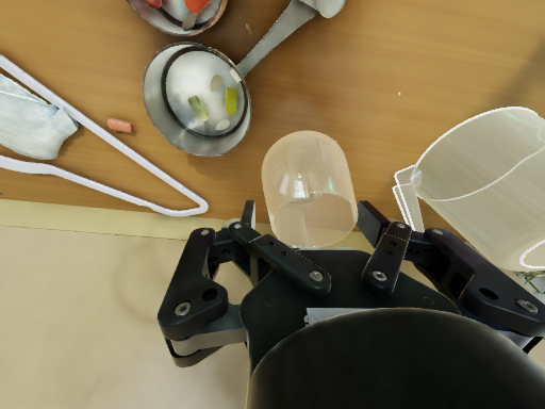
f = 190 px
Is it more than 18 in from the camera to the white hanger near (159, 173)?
No
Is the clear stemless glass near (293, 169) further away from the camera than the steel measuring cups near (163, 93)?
No
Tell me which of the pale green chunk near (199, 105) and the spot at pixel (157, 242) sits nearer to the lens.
The pale green chunk near (199, 105)
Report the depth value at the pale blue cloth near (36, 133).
7.7 in
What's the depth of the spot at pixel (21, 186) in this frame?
10.4 in
